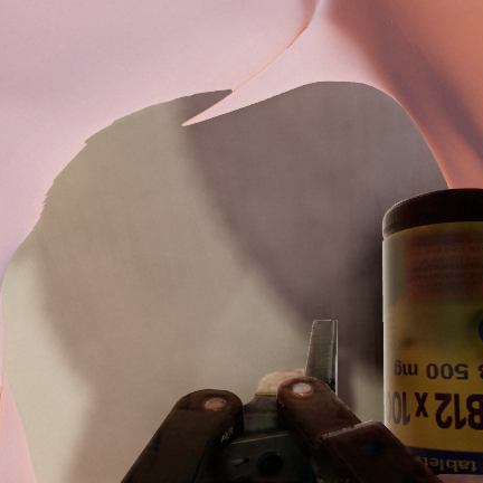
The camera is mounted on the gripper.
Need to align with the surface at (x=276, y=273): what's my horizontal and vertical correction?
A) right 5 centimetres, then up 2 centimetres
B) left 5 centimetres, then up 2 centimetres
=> B) left 5 centimetres, then up 2 centimetres
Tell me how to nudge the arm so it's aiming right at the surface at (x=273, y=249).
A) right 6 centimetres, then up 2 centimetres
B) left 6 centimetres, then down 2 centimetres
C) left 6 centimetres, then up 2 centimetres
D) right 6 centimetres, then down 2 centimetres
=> C) left 6 centimetres, then up 2 centimetres
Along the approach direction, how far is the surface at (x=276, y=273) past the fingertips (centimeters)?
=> 2 centimetres
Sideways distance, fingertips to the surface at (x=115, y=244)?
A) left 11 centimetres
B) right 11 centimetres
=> A) left 11 centimetres
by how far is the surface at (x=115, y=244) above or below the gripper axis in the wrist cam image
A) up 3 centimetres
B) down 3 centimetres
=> A) up 3 centimetres
